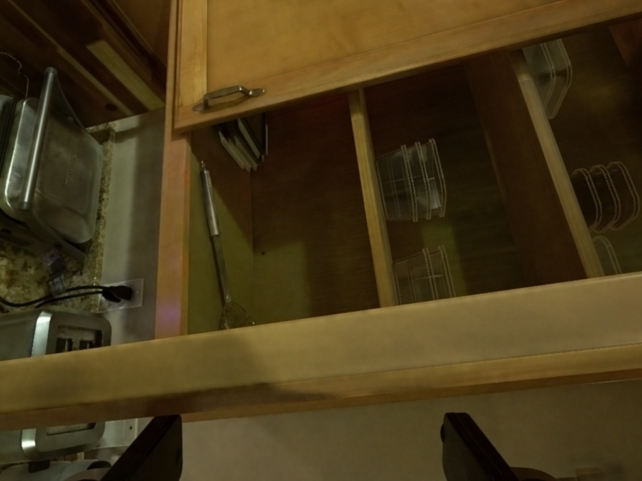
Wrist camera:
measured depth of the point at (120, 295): 93.9 cm
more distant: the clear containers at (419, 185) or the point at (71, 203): The point at (71, 203)
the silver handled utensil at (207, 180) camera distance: 72.8 cm
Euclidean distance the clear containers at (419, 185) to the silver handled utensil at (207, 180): 36.7 cm
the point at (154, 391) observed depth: 10.4 cm
